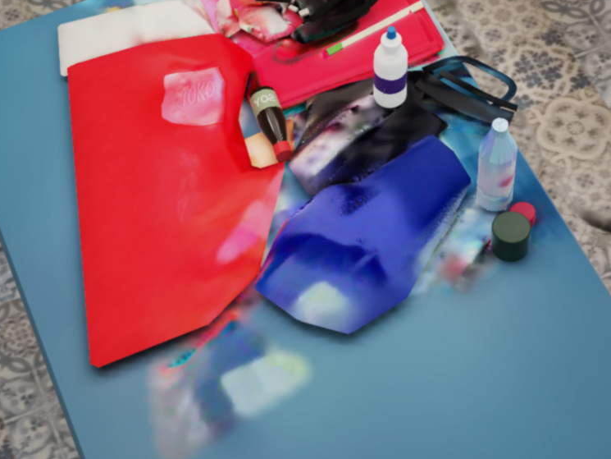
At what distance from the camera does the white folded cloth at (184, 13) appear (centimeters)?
314 centimeters
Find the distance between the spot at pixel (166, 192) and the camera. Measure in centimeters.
287 centimeters
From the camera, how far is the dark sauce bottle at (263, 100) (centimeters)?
299 centimeters
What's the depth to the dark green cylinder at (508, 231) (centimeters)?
277 centimeters
